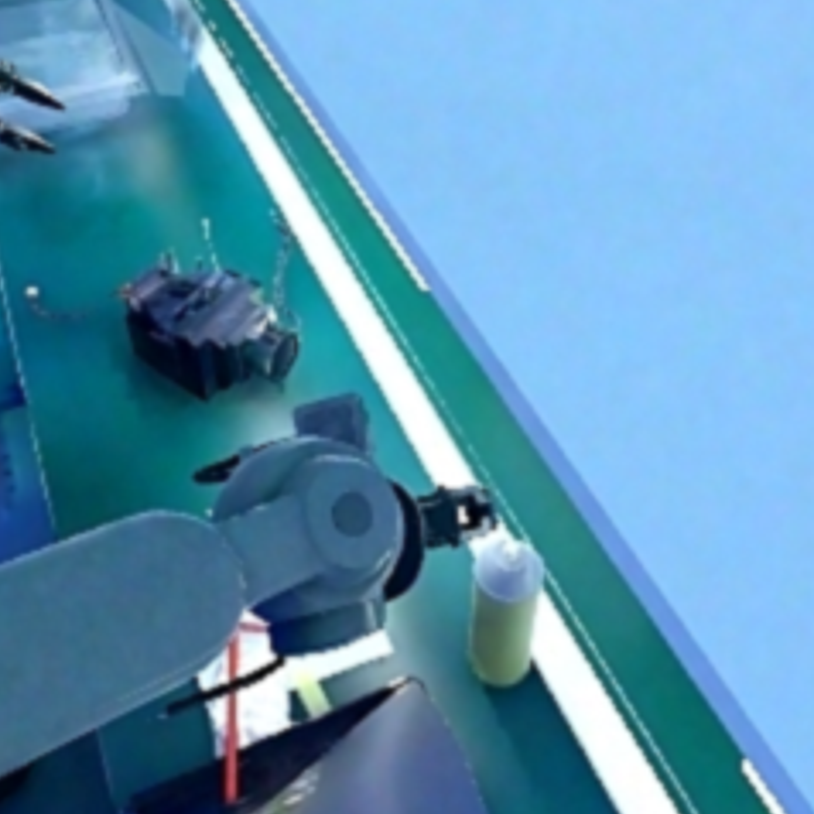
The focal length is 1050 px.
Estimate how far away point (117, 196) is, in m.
1.60
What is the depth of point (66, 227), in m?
1.54
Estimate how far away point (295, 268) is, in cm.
148.7
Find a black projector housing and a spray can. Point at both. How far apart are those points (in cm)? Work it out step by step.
Black projector housing: pixel (169, 319), depth ≈ 126.3 cm
Spray can: pixel (497, 610), depth ≈ 94.2 cm
Gap in the image plane ≈ 45.6 cm
Depth gap = 126.3 - 94.2 = 32.1 cm
Distance = sqrt(gap in the image plane^2 + depth gap^2) = sqrt(45.6^2 + 32.1^2) = 55.8 cm
